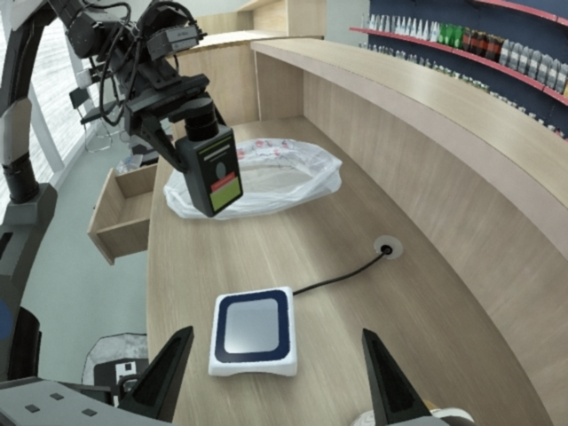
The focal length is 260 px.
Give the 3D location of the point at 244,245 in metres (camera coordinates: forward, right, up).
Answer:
(0.428, -0.067, -0.055)

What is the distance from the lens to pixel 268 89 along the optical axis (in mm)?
753

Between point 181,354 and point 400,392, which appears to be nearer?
point 400,392

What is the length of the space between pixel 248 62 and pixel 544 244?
82.2cm

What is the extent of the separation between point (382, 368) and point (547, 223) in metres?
0.127

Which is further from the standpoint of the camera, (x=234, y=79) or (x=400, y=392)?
(x=234, y=79)

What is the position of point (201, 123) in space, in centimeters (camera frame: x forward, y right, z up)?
(23.8, -8.3, 8.9)

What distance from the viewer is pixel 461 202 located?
327 millimetres

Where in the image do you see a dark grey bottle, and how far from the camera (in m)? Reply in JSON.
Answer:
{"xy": [216, 191], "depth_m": 0.288}

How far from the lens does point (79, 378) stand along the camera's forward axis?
75.4 cm

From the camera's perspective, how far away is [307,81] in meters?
0.740

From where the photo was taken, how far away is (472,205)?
0.305 m

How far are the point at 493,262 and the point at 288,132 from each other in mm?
629

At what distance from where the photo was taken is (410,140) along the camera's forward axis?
0.404 meters

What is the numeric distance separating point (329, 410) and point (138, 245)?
584mm

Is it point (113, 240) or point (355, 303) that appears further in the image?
point (113, 240)

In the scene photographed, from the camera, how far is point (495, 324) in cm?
27.6

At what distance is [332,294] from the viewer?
0.353m
